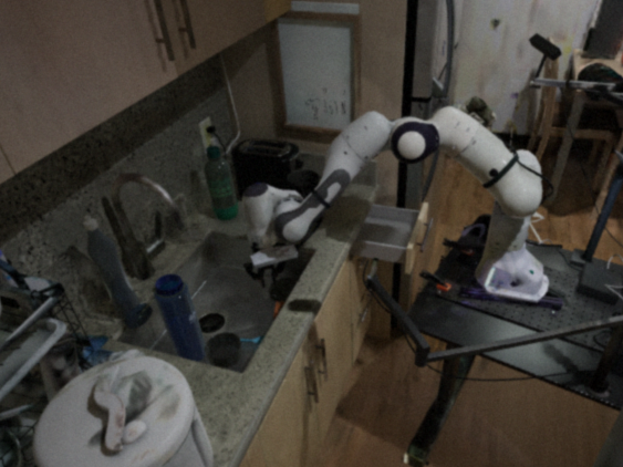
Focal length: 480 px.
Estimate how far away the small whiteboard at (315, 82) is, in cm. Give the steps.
True span ≈ 41.7 cm
Edge pixels: (315, 2), (315, 133)
Span in pixels = 133 − 2 = 131 px
Distance from the camera = focal length × true span ÷ span in pixels = 480 × 41.7 ÷ 131 = 152.8 cm
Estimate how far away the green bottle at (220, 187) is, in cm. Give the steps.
True span ≈ 22.1 cm
Edge pixels: (214, 158), (228, 220)
Span in pixels = √((228 − 214)² + (220 − 158)²) = 64 px
Distance from the camera = focal length × true span ÷ span in pixels = 480 × 22.1 ÷ 64 = 165.8 cm
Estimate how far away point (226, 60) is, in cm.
171.6
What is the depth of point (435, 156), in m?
1.793
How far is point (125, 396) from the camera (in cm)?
82.2
